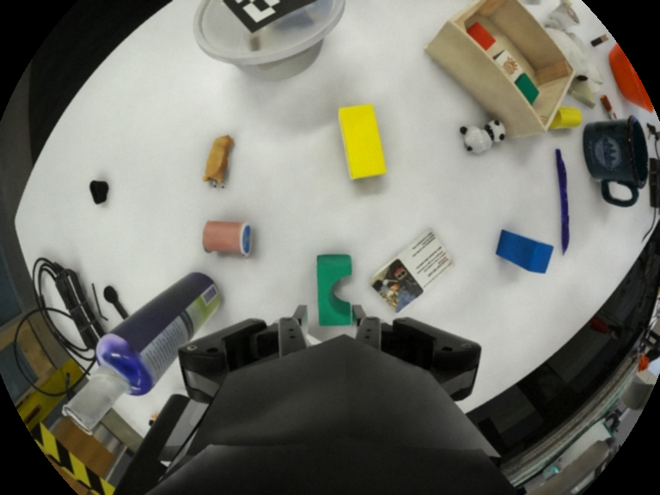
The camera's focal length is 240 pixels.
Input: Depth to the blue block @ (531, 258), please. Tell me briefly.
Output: Around 6.9 inches.
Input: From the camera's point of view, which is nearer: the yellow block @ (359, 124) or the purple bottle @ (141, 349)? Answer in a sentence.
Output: The nearer one is the purple bottle.
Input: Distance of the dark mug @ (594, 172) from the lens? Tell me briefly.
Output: Close to 7.6 inches.
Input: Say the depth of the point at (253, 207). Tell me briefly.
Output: About 8.6 inches from the camera.
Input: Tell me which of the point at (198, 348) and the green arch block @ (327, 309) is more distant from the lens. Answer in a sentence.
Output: The green arch block @ (327, 309) is deeper.
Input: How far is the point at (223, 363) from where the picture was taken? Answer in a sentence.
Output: It's 3.5 inches away.
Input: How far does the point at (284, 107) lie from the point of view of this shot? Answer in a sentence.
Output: It's roughly 7.7 inches from the lens.
